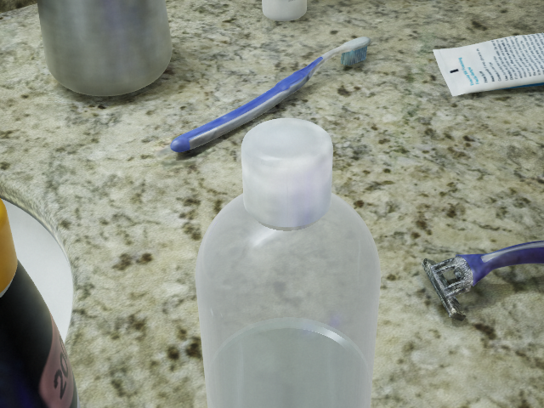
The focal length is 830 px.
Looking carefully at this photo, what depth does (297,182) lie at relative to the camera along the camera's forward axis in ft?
0.741

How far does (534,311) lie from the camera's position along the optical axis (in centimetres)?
40.3

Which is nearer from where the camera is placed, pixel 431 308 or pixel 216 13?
pixel 431 308

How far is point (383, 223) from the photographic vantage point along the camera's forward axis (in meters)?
0.459

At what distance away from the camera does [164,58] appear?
1.883ft

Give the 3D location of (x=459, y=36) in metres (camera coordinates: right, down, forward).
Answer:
(0.144, -0.129, 0.639)

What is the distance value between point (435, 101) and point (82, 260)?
0.866 ft

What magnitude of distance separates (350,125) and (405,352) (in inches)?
7.78

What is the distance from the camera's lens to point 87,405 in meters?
0.363

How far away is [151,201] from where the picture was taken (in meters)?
0.479

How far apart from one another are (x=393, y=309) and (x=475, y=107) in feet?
0.670

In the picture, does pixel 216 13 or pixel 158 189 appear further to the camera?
pixel 216 13

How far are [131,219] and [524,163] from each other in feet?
0.778

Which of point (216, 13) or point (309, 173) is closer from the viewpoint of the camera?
point (309, 173)

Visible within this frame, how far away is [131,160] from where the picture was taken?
513 millimetres

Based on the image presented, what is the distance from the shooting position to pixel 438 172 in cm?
49.7

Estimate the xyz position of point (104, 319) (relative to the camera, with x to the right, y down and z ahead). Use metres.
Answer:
(-0.082, 0.056, 0.404)

